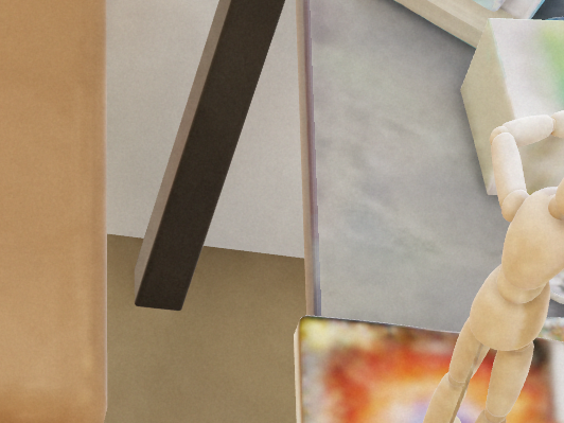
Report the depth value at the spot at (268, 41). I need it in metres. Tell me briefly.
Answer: Somewhere near 3.15 m.
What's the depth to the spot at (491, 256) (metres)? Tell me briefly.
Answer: 2.55 m, roughly.
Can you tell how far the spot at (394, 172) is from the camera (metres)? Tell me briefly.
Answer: Looks like 2.57 m.
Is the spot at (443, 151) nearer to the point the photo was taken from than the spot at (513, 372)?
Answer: No.
